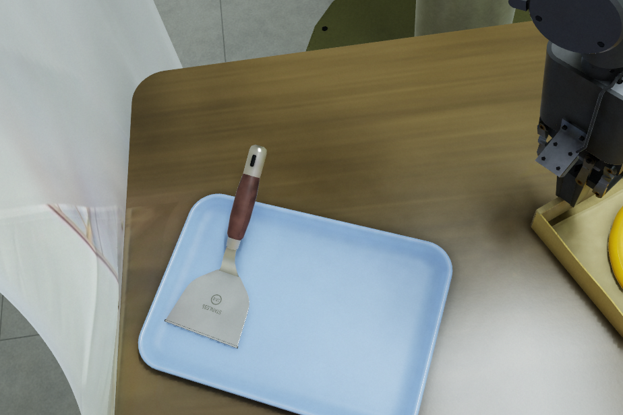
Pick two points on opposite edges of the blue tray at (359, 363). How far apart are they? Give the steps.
Actual size ≈ 22.2 cm
Edge pixels: (271, 405), (318, 216)
Size in pixels = sqrt((318 - 271)^2 + (405 - 216)^2) = 195 px
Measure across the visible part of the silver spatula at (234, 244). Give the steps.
Actual size ≈ 19.4 cm
Edge pixels: (201, 334), (261, 173)
Size in pixels = sqrt((261 - 201)^2 + (334 - 173)^2) = 172 px
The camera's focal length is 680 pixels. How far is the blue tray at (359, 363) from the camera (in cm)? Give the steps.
Depth = focal length * actual size / size in pixels = 680 * 22.2 / 195 = 77.4 cm
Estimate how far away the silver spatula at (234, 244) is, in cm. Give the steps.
Depth = focal length * actual size / size in pixels = 680 * 19.4 / 172 = 76.7 cm
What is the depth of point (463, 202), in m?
0.791
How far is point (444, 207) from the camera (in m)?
0.792
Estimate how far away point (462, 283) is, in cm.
75.1
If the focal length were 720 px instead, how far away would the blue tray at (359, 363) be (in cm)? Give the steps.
Depth = focal length * actual size / size in pixels = 720 * 22.2 / 195 = 82.0 cm
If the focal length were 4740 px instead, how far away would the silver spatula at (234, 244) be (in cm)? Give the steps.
Depth = focal length * actual size / size in pixels = 4740 * 19.4 / 172 = 534.6 cm
